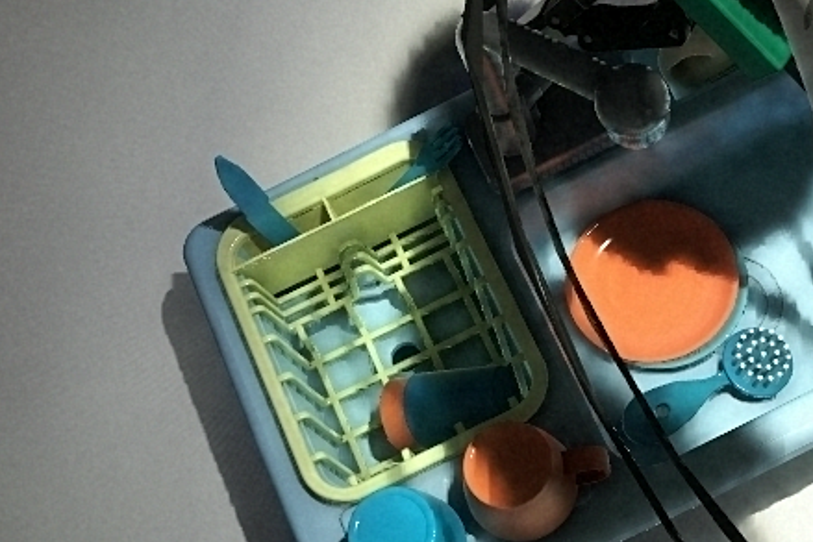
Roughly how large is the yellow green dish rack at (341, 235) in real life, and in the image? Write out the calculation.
Physical size ≈ 14.0 cm
Edges: (261, 377), (495, 265)
Size in the image = √((495 − 261)² + (377 − 265)²) = 259 px
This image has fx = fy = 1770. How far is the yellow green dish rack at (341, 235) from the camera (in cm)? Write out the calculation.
Distance from the camera = focal length × physical size / size in the image = 1770 × 14.0 / 259 = 95.7 cm
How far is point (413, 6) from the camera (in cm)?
114.5
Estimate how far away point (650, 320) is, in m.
0.992
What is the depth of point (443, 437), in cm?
95.4
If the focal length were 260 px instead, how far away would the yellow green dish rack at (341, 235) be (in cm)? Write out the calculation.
Distance from the camera = focal length × physical size / size in the image = 260 × 14.0 / 259 = 14.1 cm
